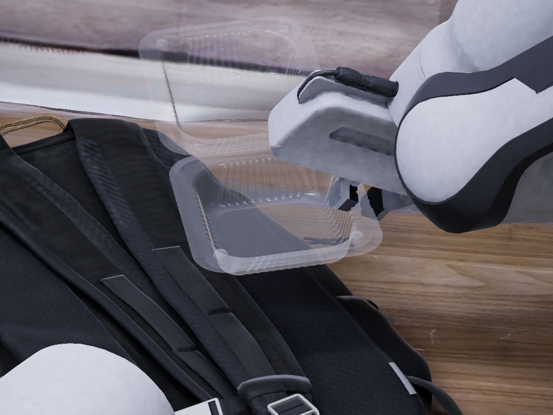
Depth estimate for the spot at pixel (347, 152), please. Report lengths in m. Digits only. 1.48
I need to know: is the spot at pixel (105, 178) over 1 m from the camera? Return a boolean. true
How much distance separates the camera from the spot at pixel (344, 380) (m)? Digits only. 1.54
Estimate depth: the spot at pixel (128, 287). Report lengths in m. Digits only. 1.61
Range to the spot at pixel (407, 66) (m)? Digits only. 1.45
Tell me if the spot at pixel (541, 313) is nearer to the camera than 0.8 m. Return a boolean. false
